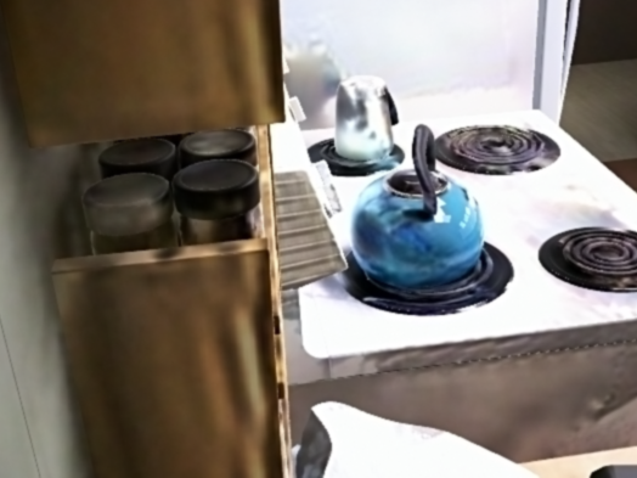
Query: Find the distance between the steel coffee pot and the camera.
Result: 1.5 meters
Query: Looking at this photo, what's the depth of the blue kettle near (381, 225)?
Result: 1.1 meters
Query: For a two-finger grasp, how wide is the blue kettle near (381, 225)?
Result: 0.2 meters
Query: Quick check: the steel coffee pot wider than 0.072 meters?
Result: yes
